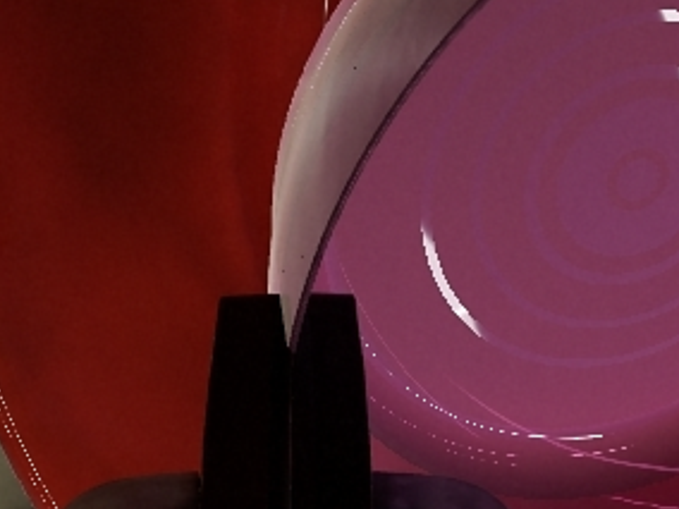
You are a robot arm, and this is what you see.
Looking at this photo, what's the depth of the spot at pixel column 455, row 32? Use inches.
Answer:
about 5 inches
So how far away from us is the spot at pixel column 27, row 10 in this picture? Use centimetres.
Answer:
about 15 centimetres
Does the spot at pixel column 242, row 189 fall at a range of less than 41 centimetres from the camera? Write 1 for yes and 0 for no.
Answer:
1
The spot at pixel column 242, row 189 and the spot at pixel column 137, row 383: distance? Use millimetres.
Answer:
about 26 millimetres
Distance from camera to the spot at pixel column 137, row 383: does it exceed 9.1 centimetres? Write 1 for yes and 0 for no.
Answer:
1
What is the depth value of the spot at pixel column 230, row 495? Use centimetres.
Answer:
about 12 centimetres
